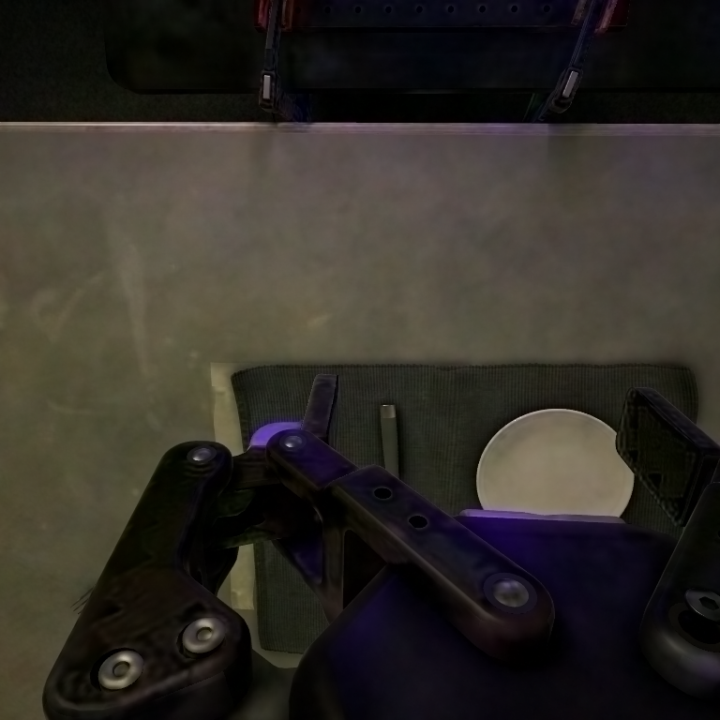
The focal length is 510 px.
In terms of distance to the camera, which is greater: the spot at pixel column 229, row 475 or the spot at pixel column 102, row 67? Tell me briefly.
I'd go with the spot at pixel column 102, row 67.

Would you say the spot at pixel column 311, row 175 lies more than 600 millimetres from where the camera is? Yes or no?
No.

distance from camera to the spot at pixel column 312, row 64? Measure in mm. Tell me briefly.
I'd say 450 millimetres.

